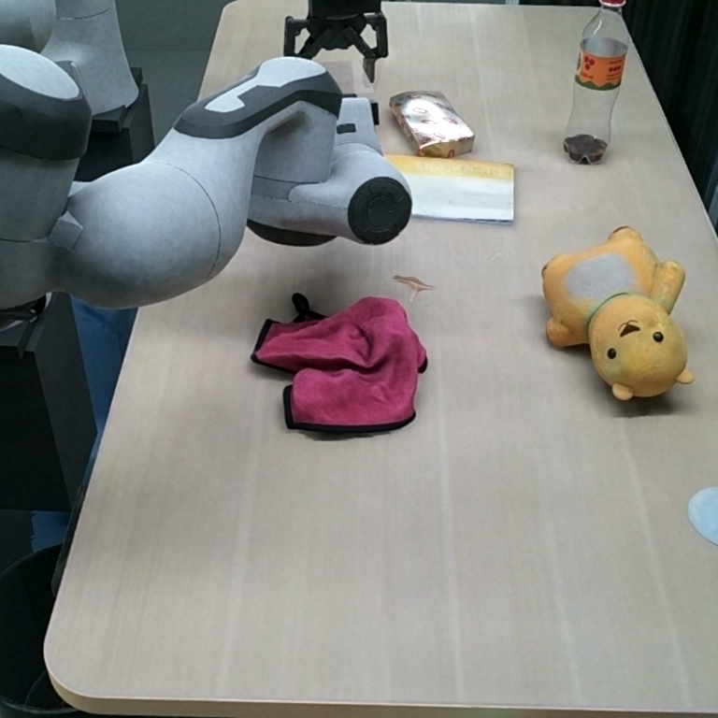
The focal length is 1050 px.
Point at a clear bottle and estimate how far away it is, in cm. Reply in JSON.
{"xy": [611, 47], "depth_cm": 133.7}
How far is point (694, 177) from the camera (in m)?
2.11
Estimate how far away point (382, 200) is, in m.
1.04
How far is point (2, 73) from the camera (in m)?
0.68
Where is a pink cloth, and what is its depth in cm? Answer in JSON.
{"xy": [337, 363], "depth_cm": 108.1}
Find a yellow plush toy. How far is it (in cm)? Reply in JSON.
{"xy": [636, 326], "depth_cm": 104.3}
